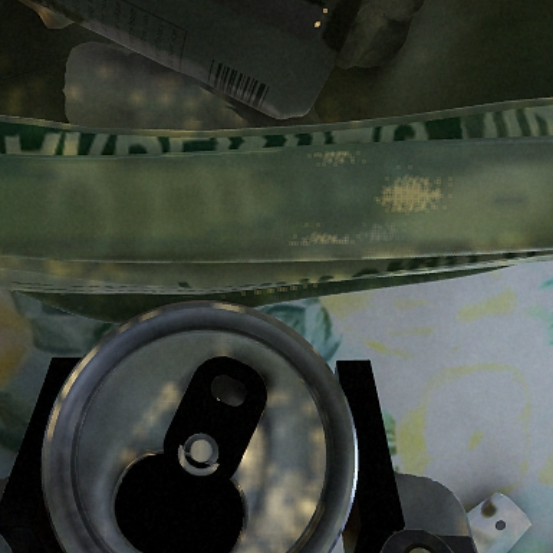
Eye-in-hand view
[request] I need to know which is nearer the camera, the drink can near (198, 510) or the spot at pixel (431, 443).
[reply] The drink can near (198, 510), by the look of it.
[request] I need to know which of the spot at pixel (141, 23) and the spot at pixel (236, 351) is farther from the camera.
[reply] The spot at pixel (141, 23) is farther.
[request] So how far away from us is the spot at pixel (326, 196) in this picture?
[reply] It's 5.0 centimeters away.
